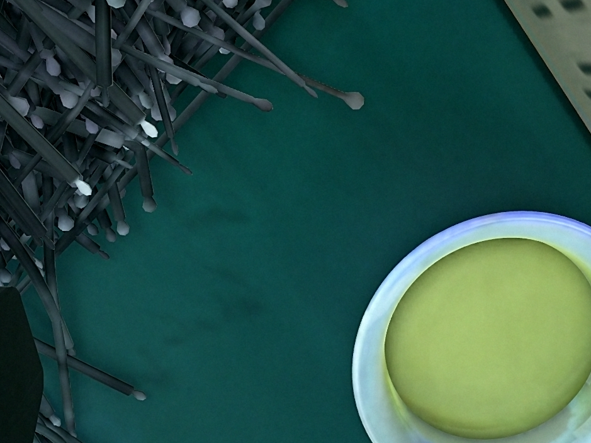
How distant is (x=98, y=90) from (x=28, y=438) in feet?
0.181

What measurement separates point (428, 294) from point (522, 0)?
5.5 centimetres

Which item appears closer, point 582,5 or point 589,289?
point 582,5

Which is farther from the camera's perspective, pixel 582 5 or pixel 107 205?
pixel 107 205

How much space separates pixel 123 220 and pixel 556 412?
0.091 metres

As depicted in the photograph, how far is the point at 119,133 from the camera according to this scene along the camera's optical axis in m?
0.134

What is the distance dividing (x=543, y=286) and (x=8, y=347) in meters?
0.101

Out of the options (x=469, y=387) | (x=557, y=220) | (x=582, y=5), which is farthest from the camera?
(x=469, y=387)

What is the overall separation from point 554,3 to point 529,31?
0.022 meters

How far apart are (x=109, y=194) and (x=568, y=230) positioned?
0.082 meters

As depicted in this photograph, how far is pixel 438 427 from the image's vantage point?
0.516ft

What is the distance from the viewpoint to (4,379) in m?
0.080

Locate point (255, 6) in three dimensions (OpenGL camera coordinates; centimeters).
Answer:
(-0.7, 3.6, -13.9)

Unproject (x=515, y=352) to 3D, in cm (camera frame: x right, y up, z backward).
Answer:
(4.2, -2.5, -15.4)

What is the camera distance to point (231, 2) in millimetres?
128

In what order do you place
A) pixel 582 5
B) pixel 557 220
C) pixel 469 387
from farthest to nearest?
1. pixel 469 387
2. pixel 557 220
3. pixel 582 5

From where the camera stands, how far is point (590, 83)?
12.5 centimetres

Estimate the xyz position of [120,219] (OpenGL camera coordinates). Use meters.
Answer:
(-0.032, 0.000, -0.154)

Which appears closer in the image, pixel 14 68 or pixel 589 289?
pixel 14 68

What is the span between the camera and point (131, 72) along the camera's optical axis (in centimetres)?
13.1

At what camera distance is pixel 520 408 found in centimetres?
15.7

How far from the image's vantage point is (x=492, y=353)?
0.504 feet

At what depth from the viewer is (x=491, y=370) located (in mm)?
155
